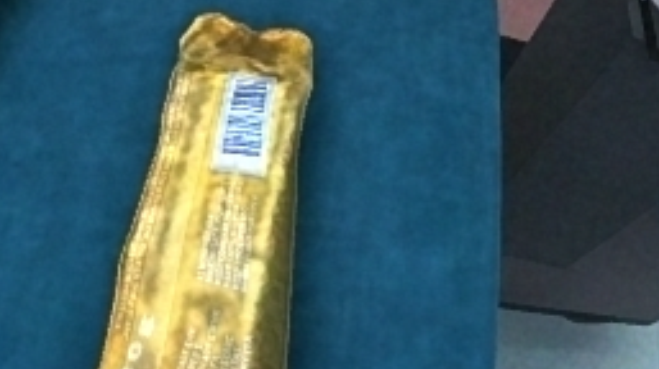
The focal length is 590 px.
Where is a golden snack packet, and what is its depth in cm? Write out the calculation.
Pixel: (183, 272)
Edge pixels: (128, 240), (292, 282)
Span in the image = sqrt((292 - 128)**2 + (282 - 240)**2) = 169 px
True span ~ 5.9 cm
Depth = focal length * true span / span in the image = 590 * 5.9 / 169 = 20.6 cm
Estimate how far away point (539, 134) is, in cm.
46.5
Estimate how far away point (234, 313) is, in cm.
18.9
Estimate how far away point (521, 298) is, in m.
0.91
